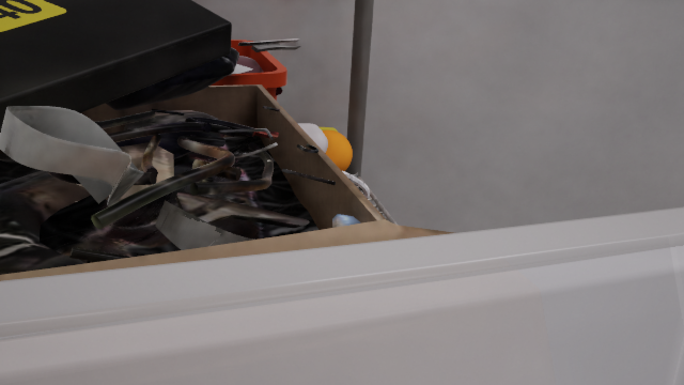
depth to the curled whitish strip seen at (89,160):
16 centimetres
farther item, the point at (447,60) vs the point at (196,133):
the point at (447,60)
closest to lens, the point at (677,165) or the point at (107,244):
the point at (107,244)
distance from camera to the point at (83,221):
28 centimetres
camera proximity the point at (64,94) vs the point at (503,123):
the point at (64,94)
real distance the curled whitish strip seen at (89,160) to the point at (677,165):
115 centimetres
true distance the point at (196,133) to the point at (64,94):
12 centimetres
